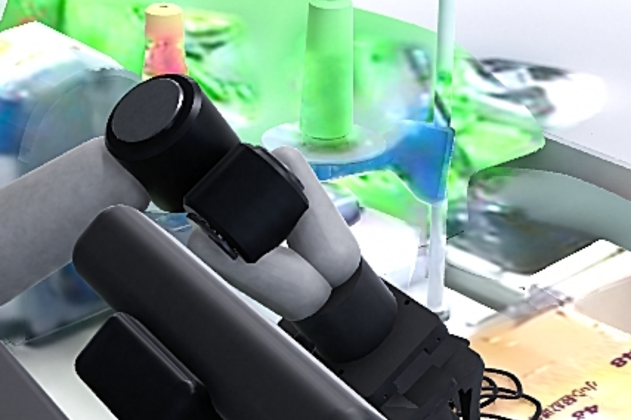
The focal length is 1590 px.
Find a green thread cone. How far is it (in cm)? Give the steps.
Position in the image: (324, 98)
Edges: (304, 60), (353, 60)
Apparent size = 353 - 304 = 49 px
Physical size ≈ 4.1 cm
Depth = focal length * physical size / apparent size = 1590 * 4.1 / 49 = 133.0 cm
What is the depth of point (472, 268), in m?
1.637
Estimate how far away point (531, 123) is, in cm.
190.7
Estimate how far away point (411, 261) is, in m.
1.562
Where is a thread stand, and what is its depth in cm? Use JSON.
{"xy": [424, 178], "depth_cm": 143.1}
